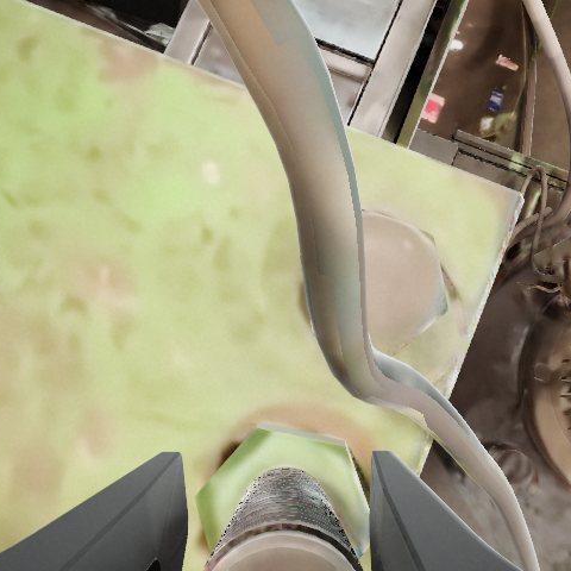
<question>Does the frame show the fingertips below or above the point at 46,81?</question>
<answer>Below</answer>
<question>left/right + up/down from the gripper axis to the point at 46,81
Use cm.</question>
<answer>Left: 7.6 centimeters and up: 5.0 centimeters</answer>
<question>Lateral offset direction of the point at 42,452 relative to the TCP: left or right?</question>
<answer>Left</answer>
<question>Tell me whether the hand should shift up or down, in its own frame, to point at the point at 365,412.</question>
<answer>Down</answer>
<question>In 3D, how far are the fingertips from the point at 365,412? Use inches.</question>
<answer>Roughly 3.1 inches</answer>
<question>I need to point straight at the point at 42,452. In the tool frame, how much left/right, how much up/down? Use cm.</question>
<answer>Left: 7.0 centimeters and down: 4.2 centimeters</answer>
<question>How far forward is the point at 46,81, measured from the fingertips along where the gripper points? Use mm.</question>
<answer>Roughly 119 millimeters</answer>
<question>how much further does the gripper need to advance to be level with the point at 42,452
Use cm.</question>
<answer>Roughly 6.5 centimeters</answer>
